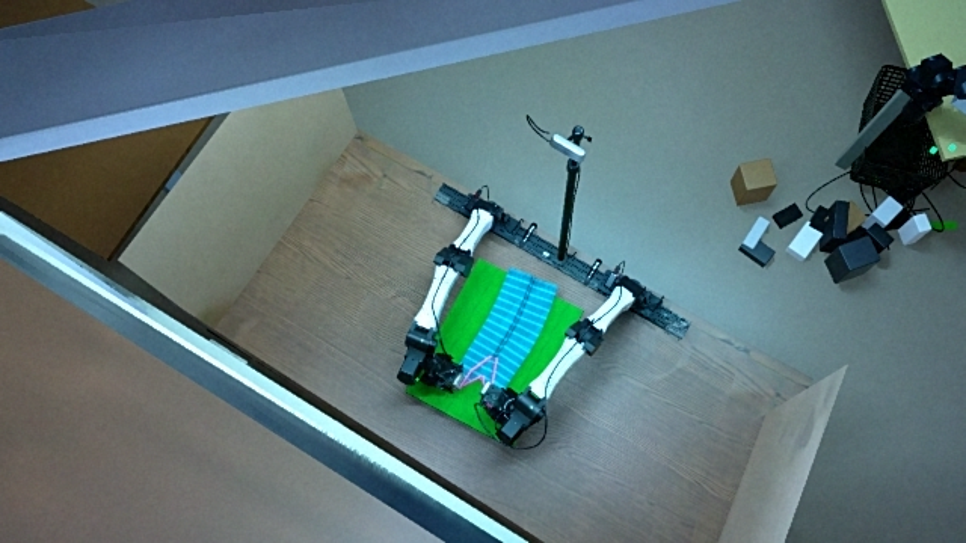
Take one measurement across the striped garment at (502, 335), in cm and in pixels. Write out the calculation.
Actual size ≈ 15.8 cm
Edge pixels: (483, 325), (529, 350)
Size in the image = √((529 − 483)² + (350 − 325)²) = 52 px
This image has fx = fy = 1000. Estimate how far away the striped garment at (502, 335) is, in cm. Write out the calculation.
Distance from the camera = focal length × actual size / size in the image = 1000 × 15.8 / 52 = 303.8 cm
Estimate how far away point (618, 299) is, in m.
2.889
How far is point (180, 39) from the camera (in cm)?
113.6
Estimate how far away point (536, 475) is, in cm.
295.9
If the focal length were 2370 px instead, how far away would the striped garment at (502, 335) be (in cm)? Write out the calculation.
Distance from the camera = focal length × actual size / size in the image = 2370 × 15.8 / 52 = 720.1 cm
